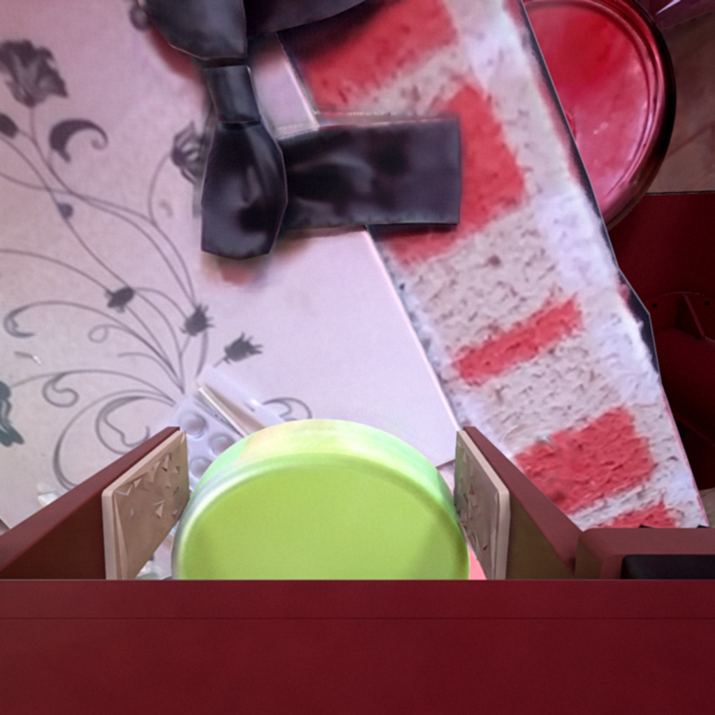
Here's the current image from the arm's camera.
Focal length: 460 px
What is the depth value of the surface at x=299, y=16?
199 mm
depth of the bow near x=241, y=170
215 mm
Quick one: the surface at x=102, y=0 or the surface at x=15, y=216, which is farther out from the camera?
the surface at x=15, y=216
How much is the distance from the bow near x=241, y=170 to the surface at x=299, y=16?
69 mm
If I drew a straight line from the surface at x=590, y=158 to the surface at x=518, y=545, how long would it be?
664 mm
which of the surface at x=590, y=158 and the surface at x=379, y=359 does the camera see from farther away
the surface at x=590, y=158
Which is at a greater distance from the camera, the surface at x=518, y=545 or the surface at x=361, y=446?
the surface at x=361, y=446
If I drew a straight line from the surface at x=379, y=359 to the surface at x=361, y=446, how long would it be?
146 mm
